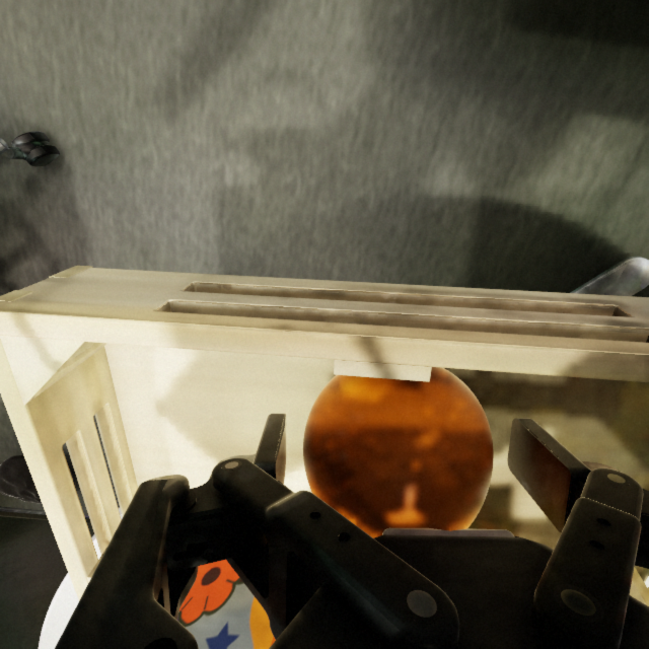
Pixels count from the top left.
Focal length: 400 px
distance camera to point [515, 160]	79.5 centimeters
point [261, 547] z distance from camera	10.9 centimeters
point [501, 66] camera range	73.5 centimeters
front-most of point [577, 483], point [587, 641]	Point [587, 641]
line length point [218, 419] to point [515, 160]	82.4 centimeters
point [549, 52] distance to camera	71.8 centimeters
